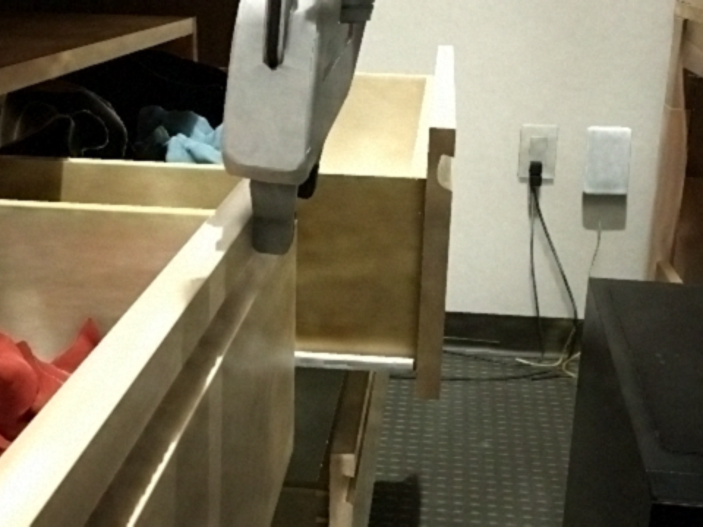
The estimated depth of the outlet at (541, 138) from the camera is 2.03 m.
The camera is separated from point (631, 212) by 2.07 m.
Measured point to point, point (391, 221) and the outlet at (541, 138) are 1.39 m apart.
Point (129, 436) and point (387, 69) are 1.81 m apart.
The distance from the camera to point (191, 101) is 1.19 m.
